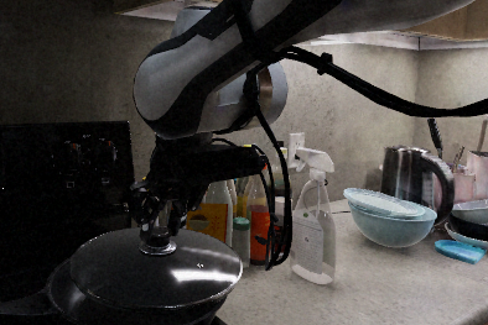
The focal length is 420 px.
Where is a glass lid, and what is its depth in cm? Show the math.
Position in the image: (97, 263)
Edges: (69, 270), (242, 270)
Span in the image = 242 - 69 = 173 px
Actual span: about 25.4 cm
Depth = focal length * actual span / span in the image = 420 * 25.4 / 173 = 61.7 cm
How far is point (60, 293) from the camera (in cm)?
64.0
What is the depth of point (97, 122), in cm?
87.5
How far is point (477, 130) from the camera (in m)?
1.609
